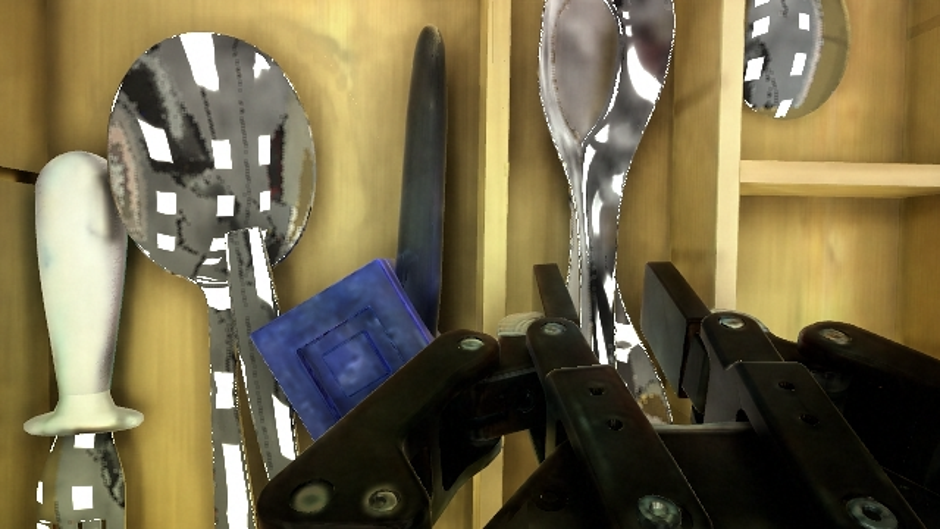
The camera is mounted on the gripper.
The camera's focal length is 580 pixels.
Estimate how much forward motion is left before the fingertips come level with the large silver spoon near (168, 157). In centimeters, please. approximately 2.5 cm
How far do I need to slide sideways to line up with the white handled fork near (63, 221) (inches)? 6.2 in to the left
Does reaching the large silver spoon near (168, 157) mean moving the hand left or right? left
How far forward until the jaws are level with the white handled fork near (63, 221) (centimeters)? approximately 0.9 cm
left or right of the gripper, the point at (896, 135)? right
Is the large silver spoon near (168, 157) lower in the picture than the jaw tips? no
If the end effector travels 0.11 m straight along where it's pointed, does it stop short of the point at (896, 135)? no
